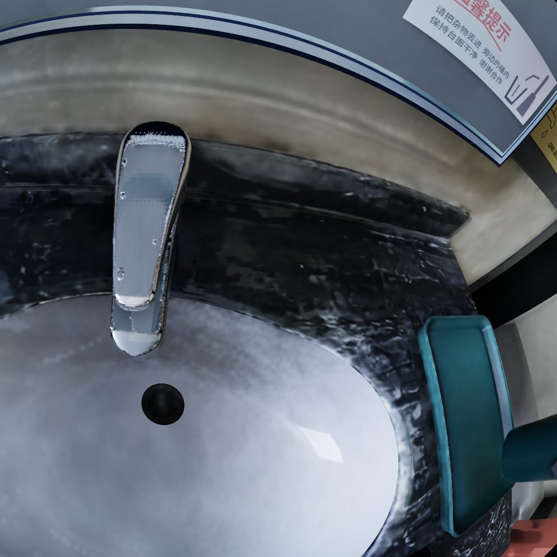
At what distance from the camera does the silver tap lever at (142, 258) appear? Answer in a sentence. From the viewpoint of this photo, the silver tap lever at (142, 258) is 4.8 inches away.
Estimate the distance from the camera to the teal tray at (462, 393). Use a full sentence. The distance between the camera and the teal tray at (462, 393) comes out to 11.0 inches.
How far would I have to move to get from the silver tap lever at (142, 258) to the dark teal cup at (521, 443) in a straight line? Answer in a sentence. The Euclidean distance from the silver tap lever at (142, 258) to the dark teal cup at (521, 443) measures 13.7 inches.
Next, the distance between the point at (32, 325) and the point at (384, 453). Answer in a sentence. From the point at (32, 325) to the point at (384, 453) it is 16.3 inches.
